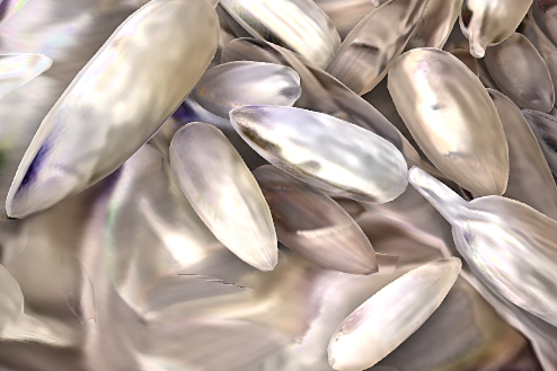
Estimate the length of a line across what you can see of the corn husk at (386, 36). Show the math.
True size: about 4.8 cm
Edge pixels: (362, 19), (403, 48)
Size in pixels = sqrt((403 - 362)^2 + (48 - 19)^2) = 50 px
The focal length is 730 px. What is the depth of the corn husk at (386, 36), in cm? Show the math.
Depth = focal length * true size / size in pixels = 730 * 4.8 / 50 = 70.1 cm
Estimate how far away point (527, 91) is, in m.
0.727
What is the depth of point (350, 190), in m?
0.589
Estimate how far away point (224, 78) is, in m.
0.621
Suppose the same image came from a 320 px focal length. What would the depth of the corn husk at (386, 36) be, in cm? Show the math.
Depth = focal length * true size / size in pixels = 320 * 4.8 / 50 = 30.7 cm
